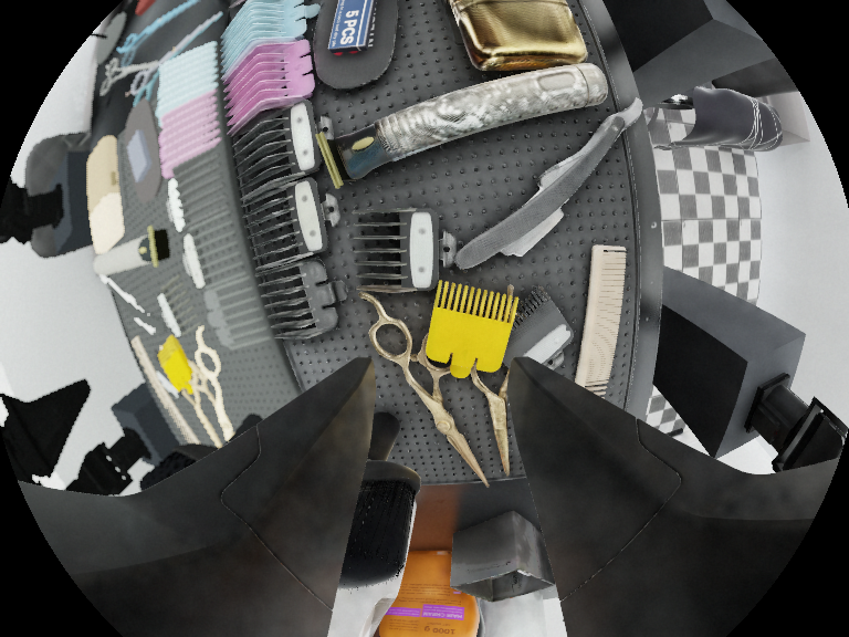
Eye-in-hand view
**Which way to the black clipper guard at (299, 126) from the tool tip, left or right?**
left

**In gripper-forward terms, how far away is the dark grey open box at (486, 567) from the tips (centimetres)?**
4.2

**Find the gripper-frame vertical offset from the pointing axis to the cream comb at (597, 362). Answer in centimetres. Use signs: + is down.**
5.5

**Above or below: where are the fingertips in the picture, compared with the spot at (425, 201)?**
Below

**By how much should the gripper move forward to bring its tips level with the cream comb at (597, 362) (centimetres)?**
9.1

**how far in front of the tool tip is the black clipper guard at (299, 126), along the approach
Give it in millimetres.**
116

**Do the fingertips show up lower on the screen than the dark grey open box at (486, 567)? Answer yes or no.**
No

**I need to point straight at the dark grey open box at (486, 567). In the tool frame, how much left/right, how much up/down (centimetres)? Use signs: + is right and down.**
5.4, 25.7

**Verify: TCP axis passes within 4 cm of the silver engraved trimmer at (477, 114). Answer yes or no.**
No

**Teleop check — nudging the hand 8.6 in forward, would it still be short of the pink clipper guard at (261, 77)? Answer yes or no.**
No

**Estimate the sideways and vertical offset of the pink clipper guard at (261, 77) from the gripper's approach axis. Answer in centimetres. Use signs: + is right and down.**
-10.5, -13.0

